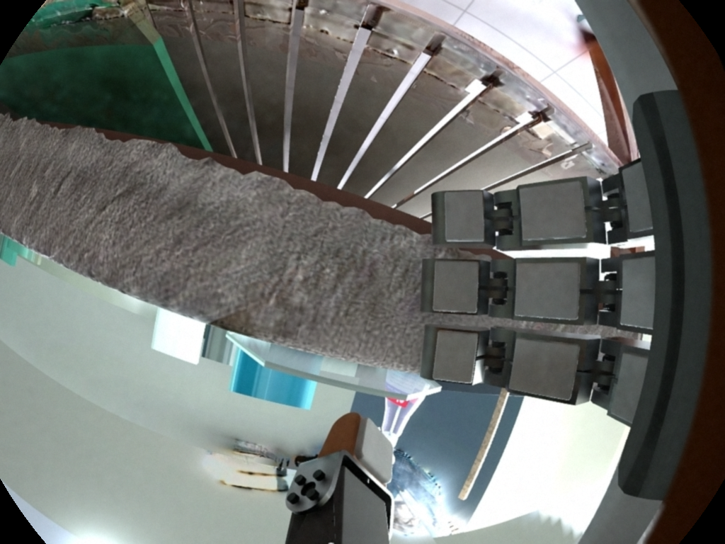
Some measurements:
(1) Range to pixel <556, 341>? In centimetres, please.
Solution: 10.9
(2) If you measured from the camera, would pixel <305, 292> or pixel <476, 213> be closer?
Solution: pixel <476, 213>
(3) What's the depth to pixel <482, 37>? In centimetres, please.
Solution: 54.1
(4) Compare the depth of pixel <356, 505> and pixel <327, 182>; which is closer to the camera?
Solution: pixel <356, 505>
(5) Given 120 cm, is pixel <587, 93> nearer the camera than that?
Solution: yes
